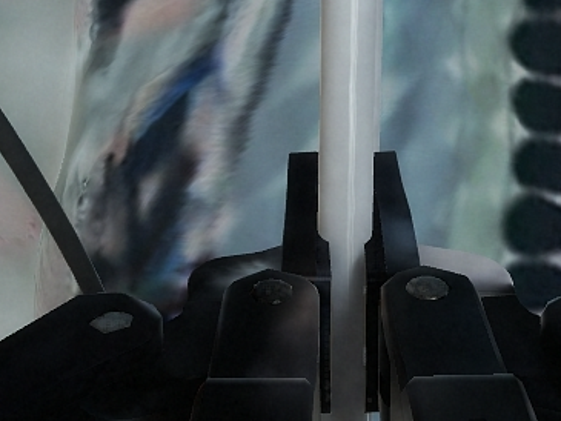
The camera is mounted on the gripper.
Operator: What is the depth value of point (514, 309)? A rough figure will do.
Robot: Around 15 centimetres.
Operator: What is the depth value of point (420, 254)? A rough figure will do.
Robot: Around 16 centimetres.
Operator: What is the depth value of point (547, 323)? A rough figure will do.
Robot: Around 14 centimetres.
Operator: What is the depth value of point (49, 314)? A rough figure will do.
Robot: Around 14 centimetres.
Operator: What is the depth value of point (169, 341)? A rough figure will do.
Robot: Around 15 centimetres.
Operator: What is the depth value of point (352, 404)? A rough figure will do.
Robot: Around 16 centimetres.
